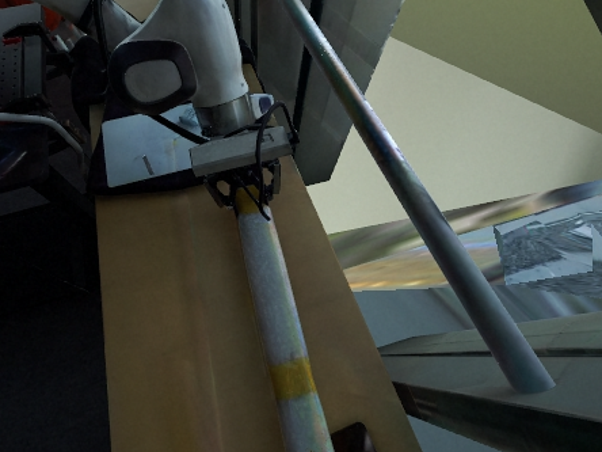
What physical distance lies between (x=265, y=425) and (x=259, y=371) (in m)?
0.077

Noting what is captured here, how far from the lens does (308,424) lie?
0.398 m

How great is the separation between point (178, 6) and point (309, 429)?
563 mm

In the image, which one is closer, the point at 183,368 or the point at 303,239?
the point at 183,368

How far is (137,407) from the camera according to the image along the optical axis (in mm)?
417

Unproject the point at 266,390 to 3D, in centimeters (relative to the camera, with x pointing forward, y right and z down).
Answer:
(46.4, -6.5, 27.3)

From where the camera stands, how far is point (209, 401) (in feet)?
1.448

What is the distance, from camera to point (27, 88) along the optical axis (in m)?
0.517

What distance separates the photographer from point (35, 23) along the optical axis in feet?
1.797

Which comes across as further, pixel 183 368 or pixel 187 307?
pixel 187 307

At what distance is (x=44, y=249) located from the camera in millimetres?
944

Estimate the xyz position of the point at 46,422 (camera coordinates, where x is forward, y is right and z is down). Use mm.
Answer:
(880, -936, 723)

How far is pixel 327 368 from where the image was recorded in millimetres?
496

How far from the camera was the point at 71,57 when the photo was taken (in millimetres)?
652

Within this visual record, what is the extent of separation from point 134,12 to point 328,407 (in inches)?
47.91

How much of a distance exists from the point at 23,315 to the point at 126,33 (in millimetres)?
1292

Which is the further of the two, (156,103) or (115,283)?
(115,283)
